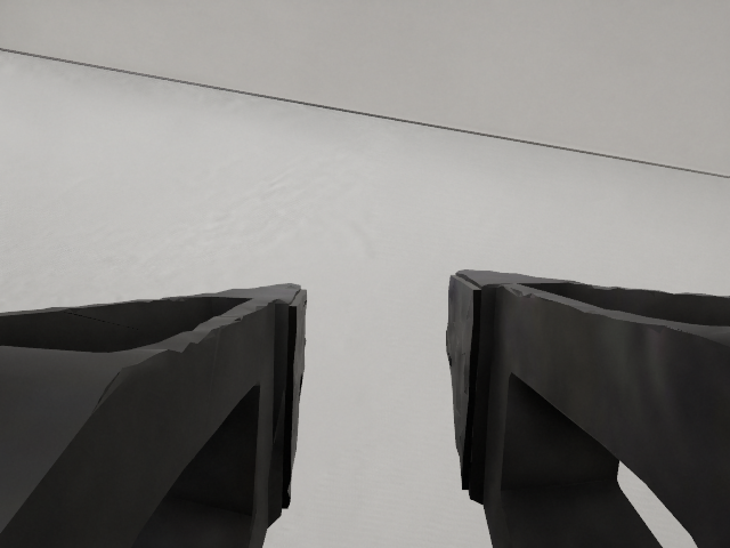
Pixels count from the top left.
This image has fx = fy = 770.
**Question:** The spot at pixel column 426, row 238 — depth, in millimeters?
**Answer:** ~443 millimeters.

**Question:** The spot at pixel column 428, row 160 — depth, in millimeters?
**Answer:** ~476 millimeters.

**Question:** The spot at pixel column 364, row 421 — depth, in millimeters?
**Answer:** ~378 millimeters.

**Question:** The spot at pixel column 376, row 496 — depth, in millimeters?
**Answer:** ~359 millimeters.

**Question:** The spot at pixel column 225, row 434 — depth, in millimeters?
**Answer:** ~72 millimeters.

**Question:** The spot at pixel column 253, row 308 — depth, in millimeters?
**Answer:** ~66 millimeters.

